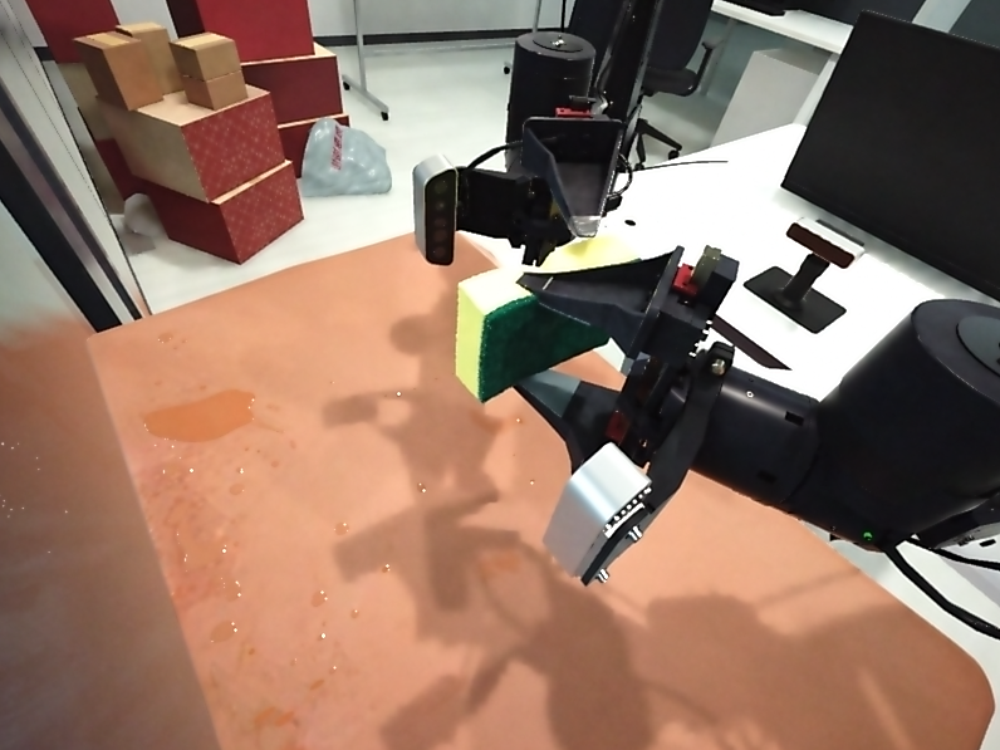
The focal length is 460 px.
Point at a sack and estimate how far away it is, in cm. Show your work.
Position in the image: (356, 172)
Opposite edges: (304, 157), (385, 157)
Size in the image = 385 - 304 = 81 px
Physical size ~ 34.7 cm
Distance from the camera = focal length * physical size / size in the image = 460 * 34.7 / 81 = 197.1 cm
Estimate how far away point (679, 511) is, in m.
0.424
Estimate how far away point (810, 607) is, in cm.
38.1
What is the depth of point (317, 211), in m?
1.876
